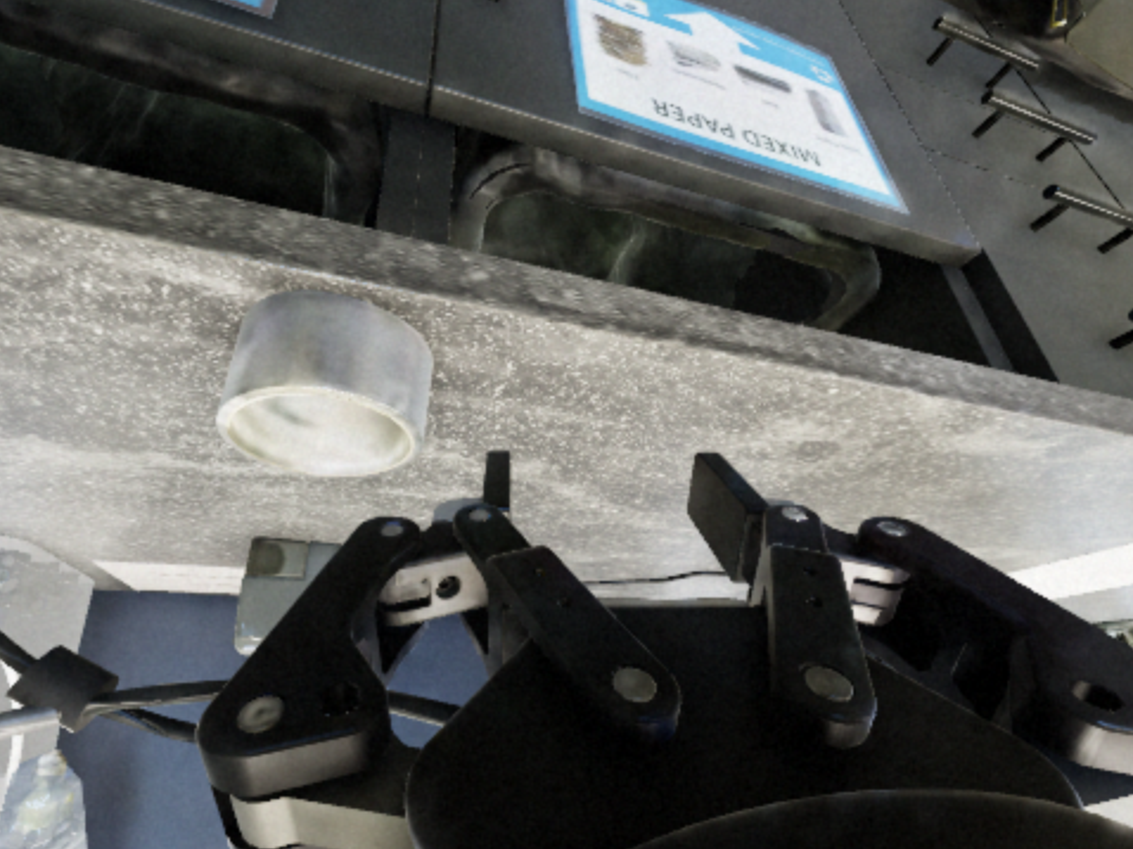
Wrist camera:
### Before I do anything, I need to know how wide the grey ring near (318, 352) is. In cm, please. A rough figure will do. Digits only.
8

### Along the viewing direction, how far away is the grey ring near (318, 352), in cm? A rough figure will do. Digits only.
22

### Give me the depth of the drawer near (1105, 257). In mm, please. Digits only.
530

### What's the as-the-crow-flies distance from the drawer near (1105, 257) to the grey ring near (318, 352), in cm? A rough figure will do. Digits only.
74

